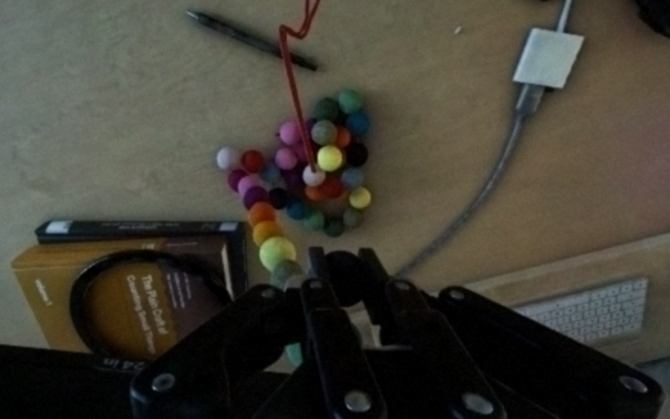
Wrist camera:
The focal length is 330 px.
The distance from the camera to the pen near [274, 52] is 35 cm.
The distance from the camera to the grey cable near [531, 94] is 42 cm.
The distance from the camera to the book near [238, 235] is 40 cm.
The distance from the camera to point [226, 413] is 7 cm.
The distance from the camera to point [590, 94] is 44 cm.
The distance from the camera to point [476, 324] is 13 cm.
